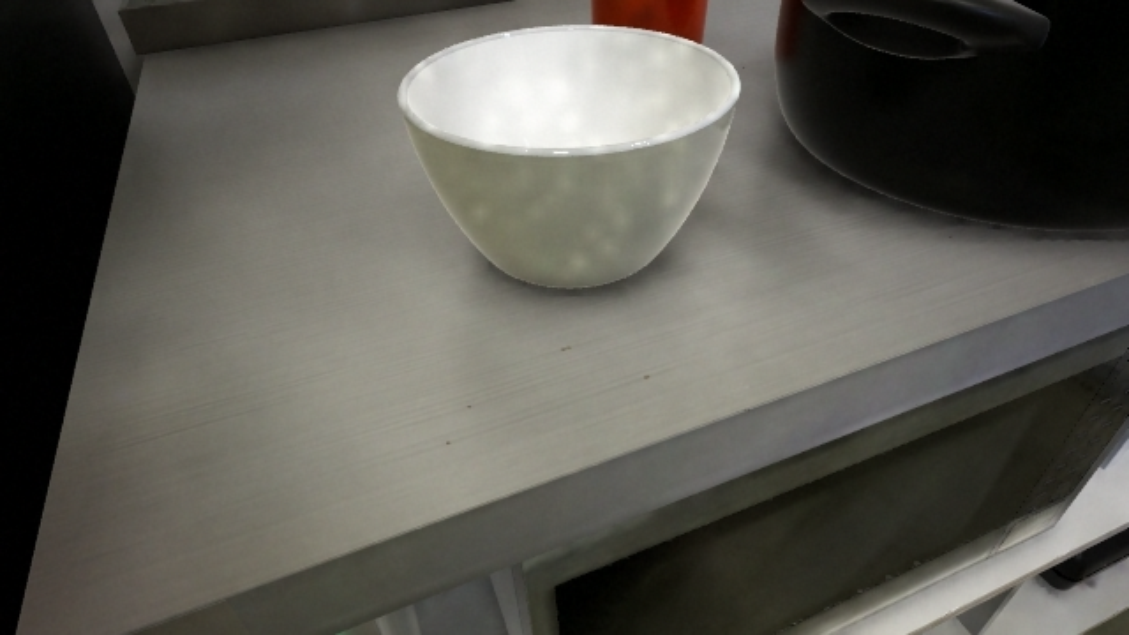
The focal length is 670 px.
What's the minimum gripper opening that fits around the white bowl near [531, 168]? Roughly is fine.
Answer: 11 cm
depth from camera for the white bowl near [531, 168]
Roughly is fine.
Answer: 22 cm
